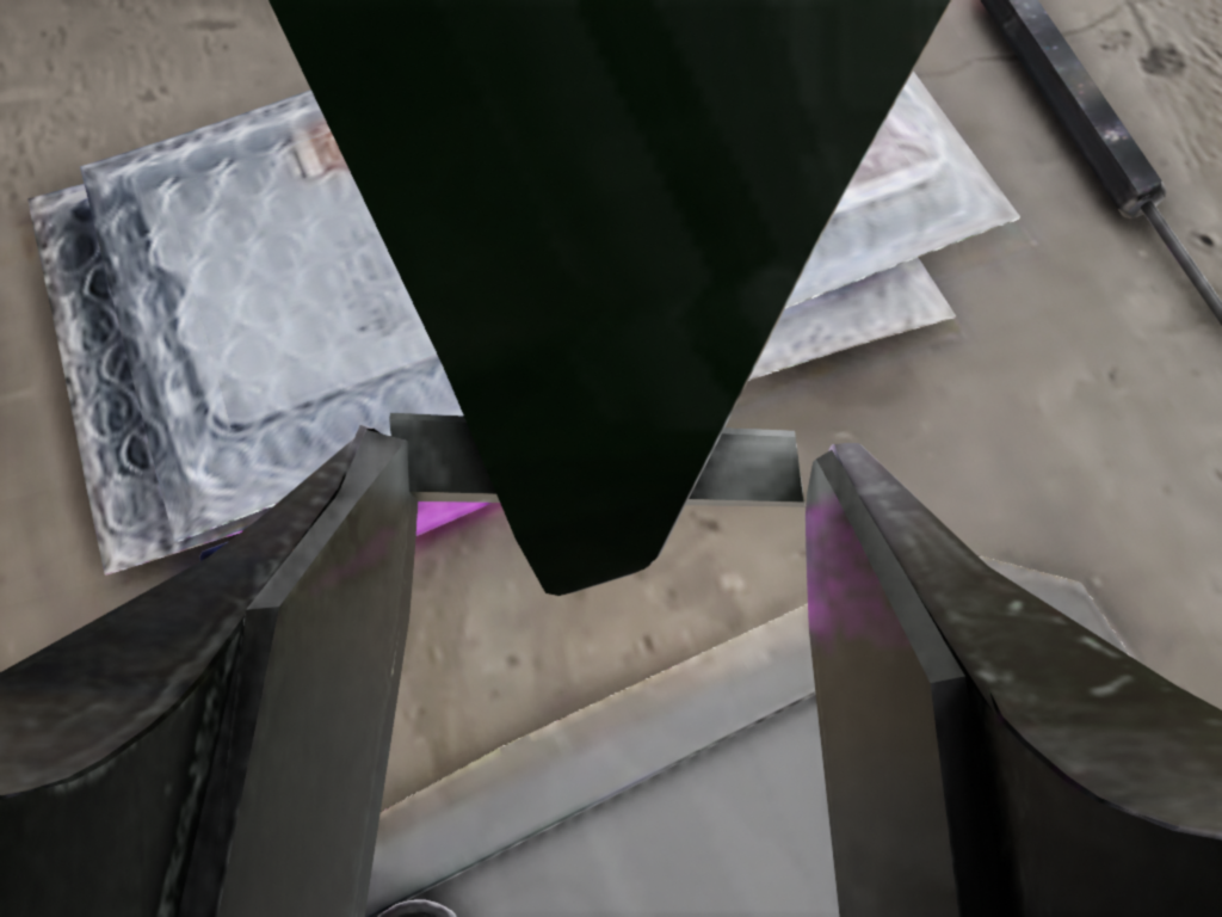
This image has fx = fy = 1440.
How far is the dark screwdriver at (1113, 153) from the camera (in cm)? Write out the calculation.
True size: about 1.1 cm
Opposite edges: (1092, 168), (1133, 140)
Size in the image = sqrt((1133 - 1092)^2 + (168 - 140)^2) = 50 px
Distance from the camera = focal length * true size / size in the image = 1440 * 1.1 / 50 = 31.7 cm
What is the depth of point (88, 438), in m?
0.282
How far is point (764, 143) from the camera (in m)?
0.126
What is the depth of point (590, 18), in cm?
11.7
